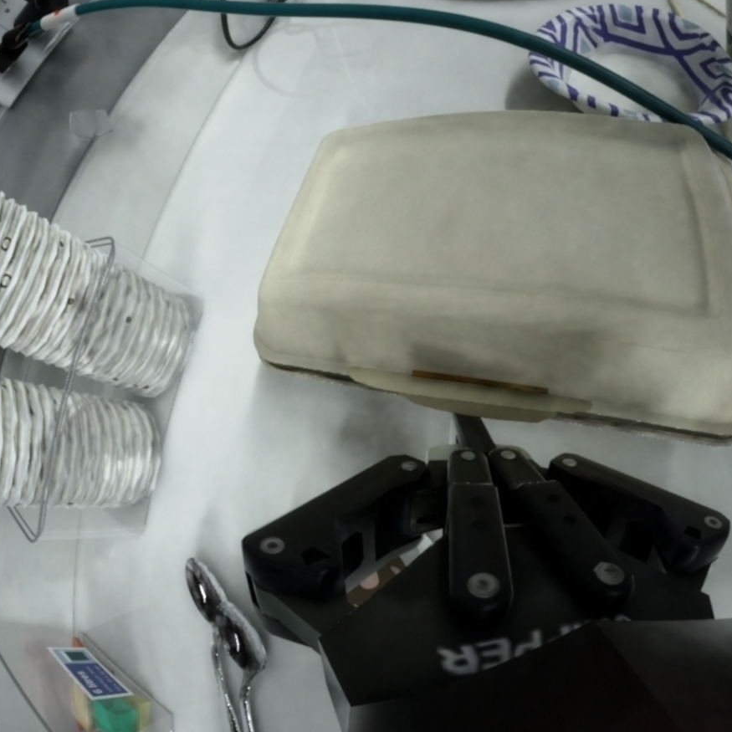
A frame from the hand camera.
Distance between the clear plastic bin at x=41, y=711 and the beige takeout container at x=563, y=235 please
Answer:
approximately 39.6 cm
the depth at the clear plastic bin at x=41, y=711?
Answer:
approximately 15.1 cm
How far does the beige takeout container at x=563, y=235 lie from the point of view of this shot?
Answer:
approximately 13.2 cm
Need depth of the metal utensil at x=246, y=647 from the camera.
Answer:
approximately 22.0 cm
